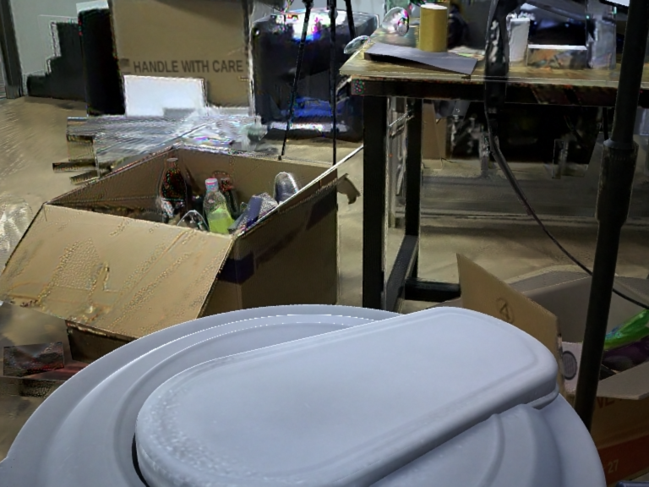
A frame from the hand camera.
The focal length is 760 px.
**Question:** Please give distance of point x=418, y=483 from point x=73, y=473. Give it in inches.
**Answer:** Roughly 1.8 inches

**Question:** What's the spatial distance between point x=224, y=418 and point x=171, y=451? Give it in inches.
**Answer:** Roughly 0.4 inches

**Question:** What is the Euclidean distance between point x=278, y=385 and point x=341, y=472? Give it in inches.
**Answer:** Roughly 0.9 inches

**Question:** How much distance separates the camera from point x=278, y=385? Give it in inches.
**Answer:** Roughly 4.5 inches

